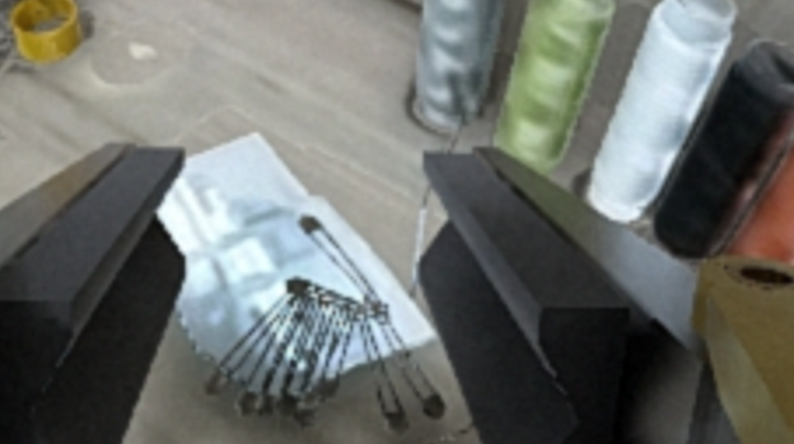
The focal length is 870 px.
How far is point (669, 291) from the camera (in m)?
0.066
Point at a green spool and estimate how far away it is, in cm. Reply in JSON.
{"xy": [564, 12], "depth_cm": 15.5}
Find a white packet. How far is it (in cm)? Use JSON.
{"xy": [229, 218], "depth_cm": 18.4}
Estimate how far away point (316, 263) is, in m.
0.178
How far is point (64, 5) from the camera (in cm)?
21.9
